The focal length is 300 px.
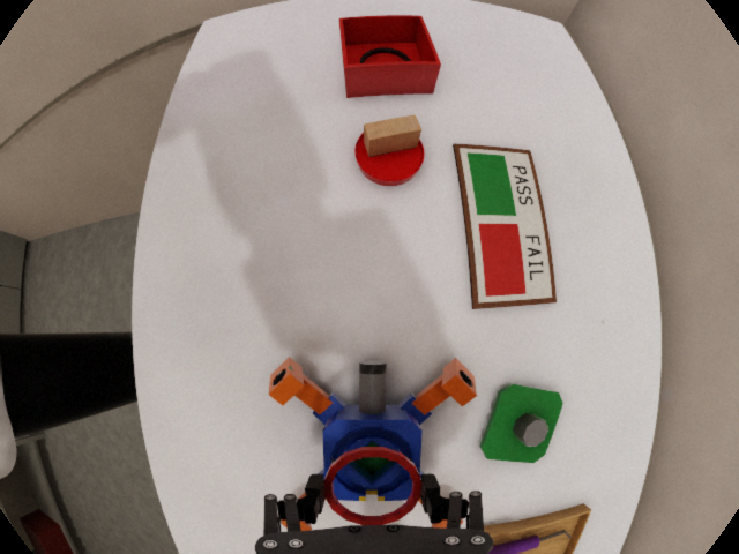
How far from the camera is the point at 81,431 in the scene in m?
0.881

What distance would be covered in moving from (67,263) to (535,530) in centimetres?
196.0

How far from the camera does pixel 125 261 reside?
3.290ft

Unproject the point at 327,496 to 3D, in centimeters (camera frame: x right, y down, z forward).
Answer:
(-2.4, 12.7, 14.0)

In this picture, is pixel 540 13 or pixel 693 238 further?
pixel 540 13

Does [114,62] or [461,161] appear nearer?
[461,161]

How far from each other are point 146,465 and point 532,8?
1.883 meters

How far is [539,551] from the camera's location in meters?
0.197

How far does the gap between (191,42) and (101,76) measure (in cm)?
23.0

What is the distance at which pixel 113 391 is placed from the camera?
0.308 metres

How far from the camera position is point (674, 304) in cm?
22.8

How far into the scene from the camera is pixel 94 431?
2.909ft

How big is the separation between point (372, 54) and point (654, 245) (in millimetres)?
417

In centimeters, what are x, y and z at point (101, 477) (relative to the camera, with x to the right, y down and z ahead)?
(-138.6, 103.4, 84.7)

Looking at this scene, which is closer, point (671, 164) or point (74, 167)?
point (671, 164)

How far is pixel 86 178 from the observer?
2.180 ft

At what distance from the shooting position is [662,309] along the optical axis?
0.813 feet

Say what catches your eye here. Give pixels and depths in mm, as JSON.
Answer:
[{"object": "housing", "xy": [350, 418], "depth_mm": 195}, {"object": "card", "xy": [498, 197], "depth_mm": 252}, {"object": "seal", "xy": [367, 453], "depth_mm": 145}, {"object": "lid", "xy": [523, 429], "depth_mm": 199}, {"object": "red open box", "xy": [386, 69], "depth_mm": 234}]
